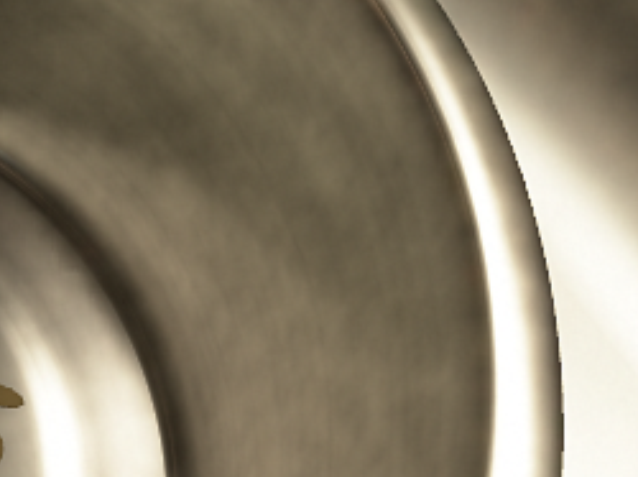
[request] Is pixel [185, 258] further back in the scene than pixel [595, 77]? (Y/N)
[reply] N
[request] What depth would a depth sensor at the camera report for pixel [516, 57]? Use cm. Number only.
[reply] 31.3
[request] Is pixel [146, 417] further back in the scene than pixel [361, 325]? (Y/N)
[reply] Y
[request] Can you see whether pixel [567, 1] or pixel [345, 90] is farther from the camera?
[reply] pixel [567, 1]
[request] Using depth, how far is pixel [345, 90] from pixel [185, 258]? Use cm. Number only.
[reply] 5.3
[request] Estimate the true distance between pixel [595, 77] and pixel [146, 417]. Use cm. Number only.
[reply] 12.5
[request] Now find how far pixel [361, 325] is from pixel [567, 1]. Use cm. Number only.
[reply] 13.3
